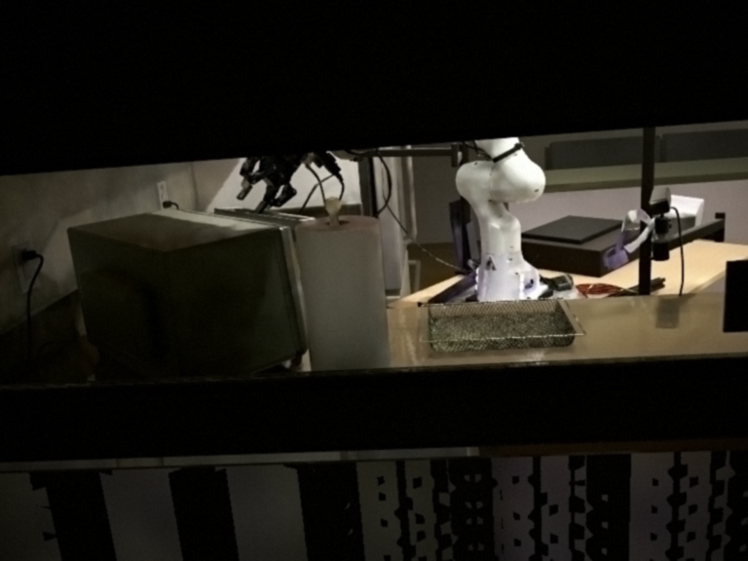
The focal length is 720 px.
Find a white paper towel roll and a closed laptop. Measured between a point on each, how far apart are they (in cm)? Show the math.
White paper towel roll: pixel (356, 279), depth ≈ 110.0 cm
Closed laptop: pixel (589, 231), depth ≈ 247.6 cm
Gap in the image plane ≈ 78.9 cm
Depth gap = 247.6 - 110.0 = 137.6 cm
Distance = √(gap in the image plane² + depth gap²) = √(78.9² + 137.6²) = 158.6 cm
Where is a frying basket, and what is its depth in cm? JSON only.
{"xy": [430, 332], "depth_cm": 146.9}
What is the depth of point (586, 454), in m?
1.064
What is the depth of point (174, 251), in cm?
115.5
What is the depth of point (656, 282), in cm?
210.7
